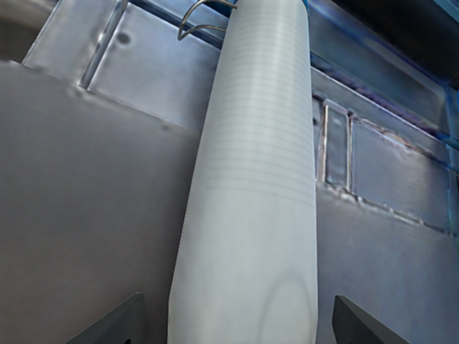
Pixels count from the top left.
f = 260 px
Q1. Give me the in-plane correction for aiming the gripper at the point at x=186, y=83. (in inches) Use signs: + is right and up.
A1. [-1.2, 3.2]

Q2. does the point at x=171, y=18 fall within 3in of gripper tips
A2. no

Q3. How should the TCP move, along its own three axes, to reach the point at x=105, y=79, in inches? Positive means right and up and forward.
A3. [-2.7, 3.3, 2.4]

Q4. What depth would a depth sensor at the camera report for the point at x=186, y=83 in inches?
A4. 6.1

